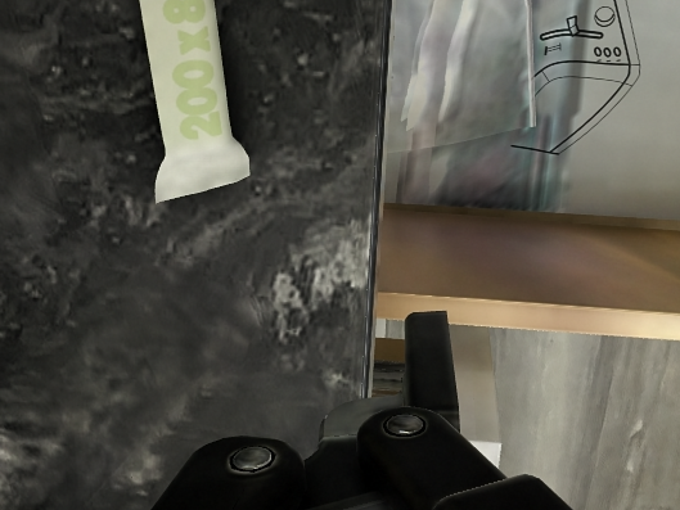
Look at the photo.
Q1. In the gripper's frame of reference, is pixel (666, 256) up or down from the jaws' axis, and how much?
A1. down 2.2 inches

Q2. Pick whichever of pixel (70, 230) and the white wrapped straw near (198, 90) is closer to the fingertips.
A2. the white wrapped straw near (198, 90)

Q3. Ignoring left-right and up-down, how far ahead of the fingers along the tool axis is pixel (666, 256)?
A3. 8.3 inches

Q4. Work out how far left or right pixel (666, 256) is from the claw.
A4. right 2.6 inches

